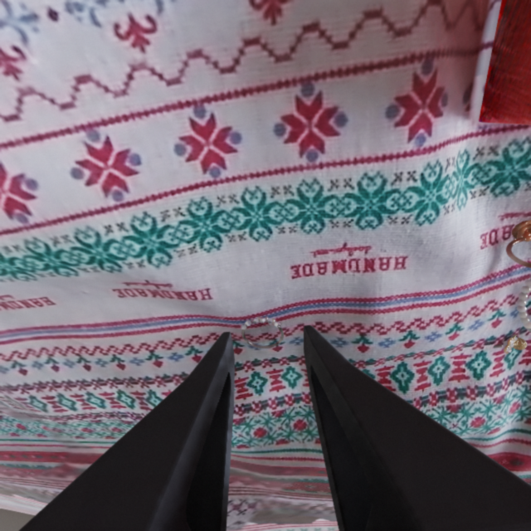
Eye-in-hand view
Q: which direction should the robot hand go, and how much, to face the surface at [507, 23] straight on
In metres, please. A rough figure will do. Digits only. Use signs: + is right and up.
A: 0.06, 0.10
Q: How far are the tips of the gripper jaws from the surface at [525, 315] (metres)? A rough figure will do. Digits only.
A: 0.11
Q: does the gripper's pointing line pass within 0.051 metres of the surface at [494, 70]
(Y/N)
A: N.
